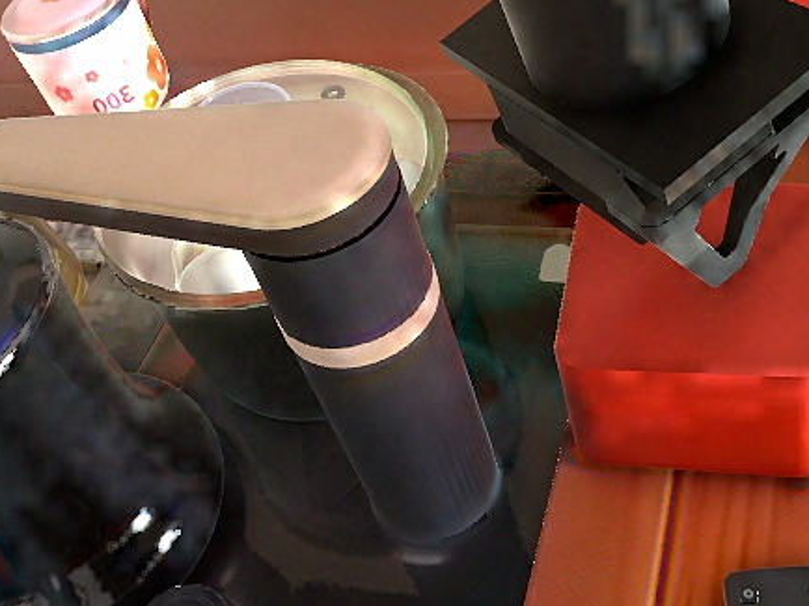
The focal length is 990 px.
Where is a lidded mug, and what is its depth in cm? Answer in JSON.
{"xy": [97, 82], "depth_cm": 60.0}
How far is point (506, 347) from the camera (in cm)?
47.3
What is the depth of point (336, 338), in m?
0.316
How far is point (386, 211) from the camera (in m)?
0.297
